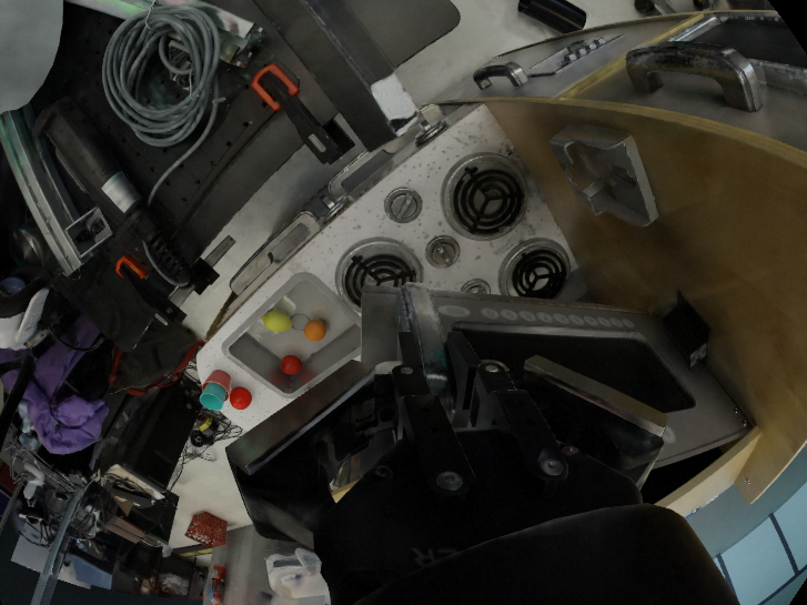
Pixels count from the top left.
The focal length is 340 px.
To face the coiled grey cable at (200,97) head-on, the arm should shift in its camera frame up.
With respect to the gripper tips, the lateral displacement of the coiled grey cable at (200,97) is 160mm left.
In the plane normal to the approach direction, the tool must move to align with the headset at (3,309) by 408mm left and 10mm up.
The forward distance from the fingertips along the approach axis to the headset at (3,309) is 52mm.
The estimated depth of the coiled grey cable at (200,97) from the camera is 204mm.
